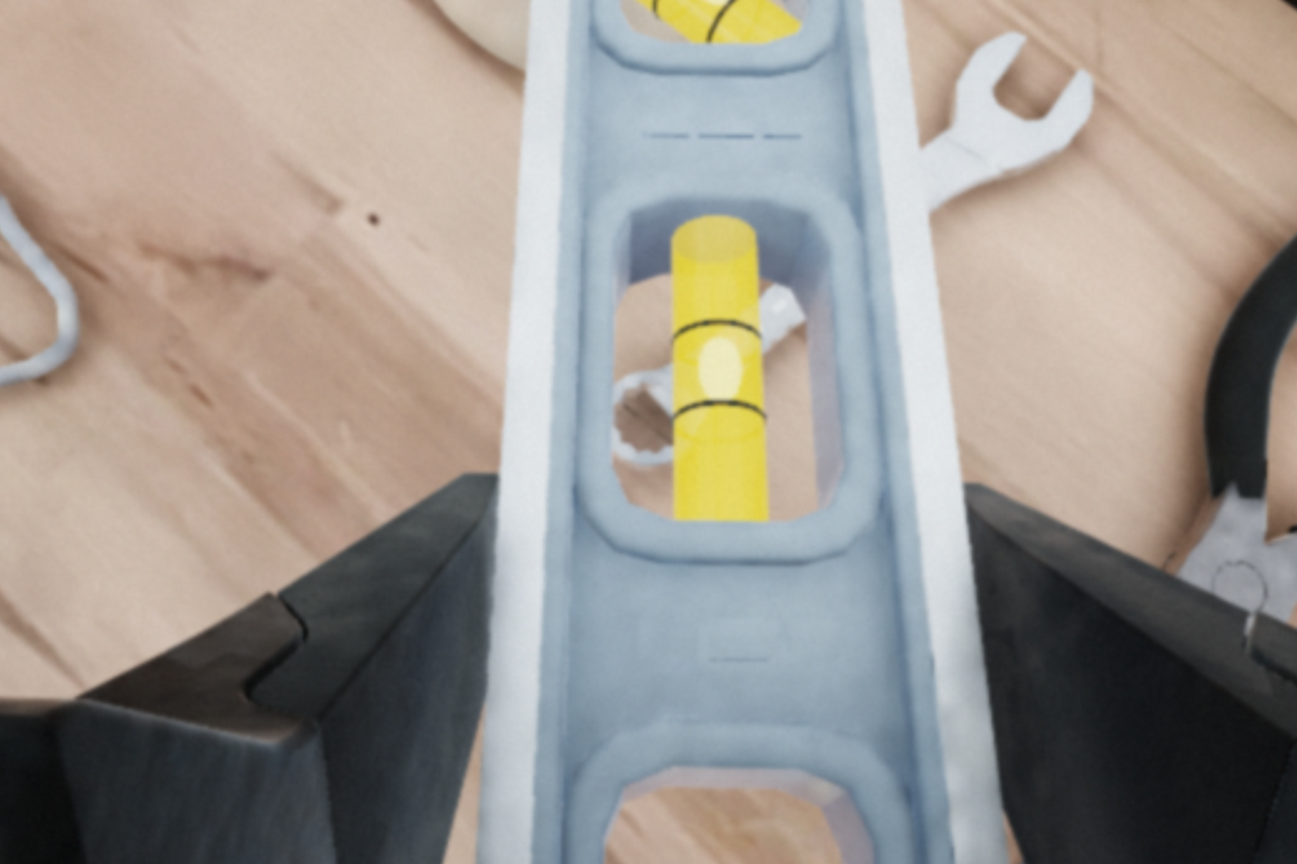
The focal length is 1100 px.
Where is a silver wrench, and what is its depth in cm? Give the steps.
Location: (997, 146)
Endpoints: (949, 109), (1041, 162)
Apparent size = √((1041 - 949)² + (162 - 109)²) = 106 px
Physical size ≈ 2.2 cm
Depth = focal length · physical size / apparent size = 1100 · 2.2 / 106 = 22.8 cm
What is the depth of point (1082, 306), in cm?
22.8
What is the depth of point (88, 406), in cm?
23.4
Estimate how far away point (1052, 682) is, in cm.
8.4
